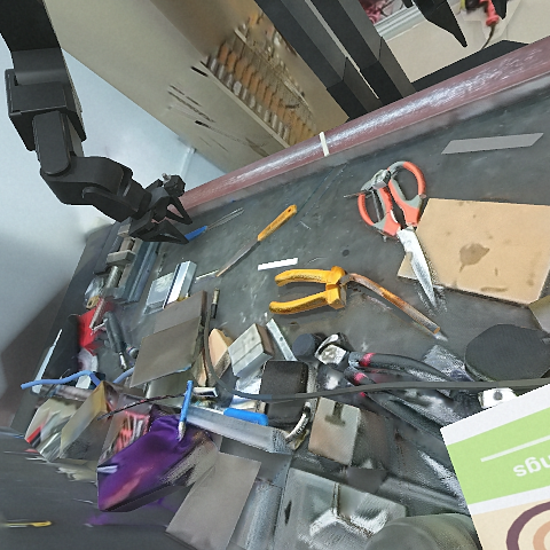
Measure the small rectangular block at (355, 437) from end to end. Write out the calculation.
Actual span ≈ 7.9 cm
Edge pixels: (313, 425), (390, 448)
Apparent span = sqrt((390 - 313)^2 + (448 - 425)^2) = 80 px
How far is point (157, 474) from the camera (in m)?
0.45
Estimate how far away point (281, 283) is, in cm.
56.0
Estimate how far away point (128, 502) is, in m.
0.43
